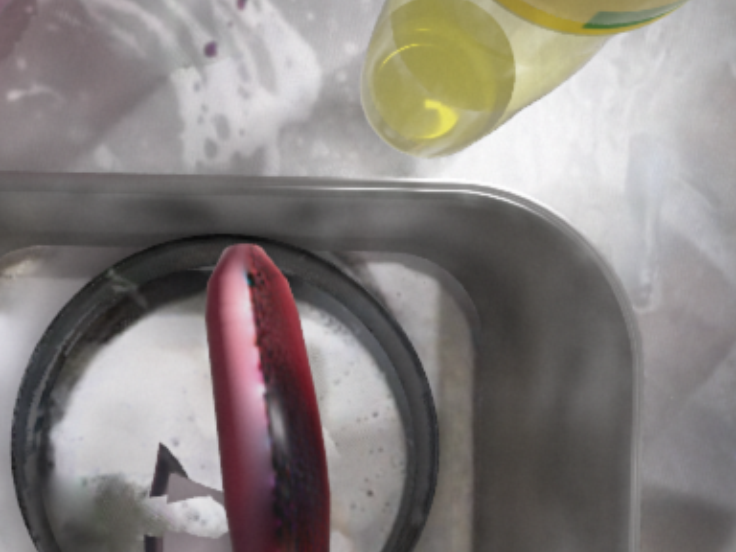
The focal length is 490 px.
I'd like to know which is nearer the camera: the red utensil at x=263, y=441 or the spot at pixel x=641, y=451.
The red utensil at x=263, y=441 is the nearer one.
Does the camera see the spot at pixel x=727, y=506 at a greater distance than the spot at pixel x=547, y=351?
No
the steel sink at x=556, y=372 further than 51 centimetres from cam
No
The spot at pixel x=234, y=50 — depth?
It's about 22.4 centimetres away.
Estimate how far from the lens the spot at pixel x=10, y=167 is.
20.4 centimetres.
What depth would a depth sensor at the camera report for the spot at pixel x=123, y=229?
About 30.6 centimetres from the camera.
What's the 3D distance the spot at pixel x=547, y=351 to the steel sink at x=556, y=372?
My estimate is 1.5 centimetres.
